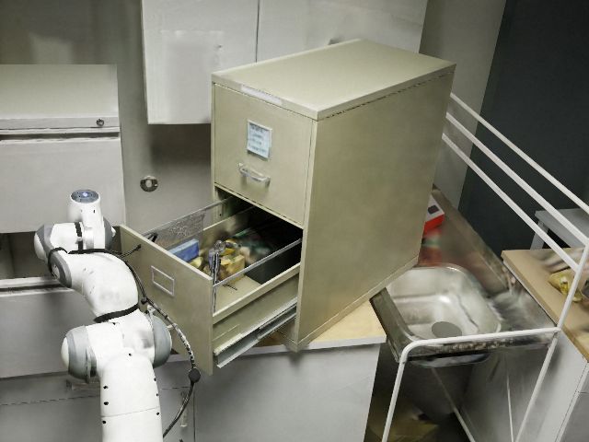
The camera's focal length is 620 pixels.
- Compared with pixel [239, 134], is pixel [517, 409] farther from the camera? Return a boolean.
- True
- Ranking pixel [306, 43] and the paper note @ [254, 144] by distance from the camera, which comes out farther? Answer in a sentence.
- Between pixel [306, 43] and the paper note @ [254, 144], the one lying at greater depth is pixel [306, 43].
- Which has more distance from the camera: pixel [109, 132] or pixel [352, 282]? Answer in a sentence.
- When pixel [352, 282] and pixel [109, 132] are compared by camera distance, the farther is pixel [352, 282].
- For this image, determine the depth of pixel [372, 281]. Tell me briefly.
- The depth of pixel [372, 281] is 7.0 feet.
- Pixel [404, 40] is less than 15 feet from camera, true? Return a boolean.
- True
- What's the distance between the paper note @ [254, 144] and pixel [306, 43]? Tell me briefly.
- Straight-line distance, the paper note @ [254, 144] to pixel [306, 43]: 2.1 feet.
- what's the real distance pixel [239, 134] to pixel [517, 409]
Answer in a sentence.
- Pixel [517, 409] lies at a distance from pixel [239, 134] of about 5.2 feet.
